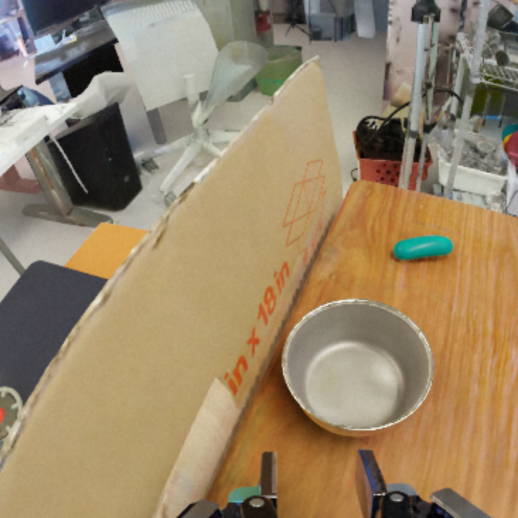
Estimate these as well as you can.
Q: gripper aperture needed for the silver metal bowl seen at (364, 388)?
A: About 4.6 in.
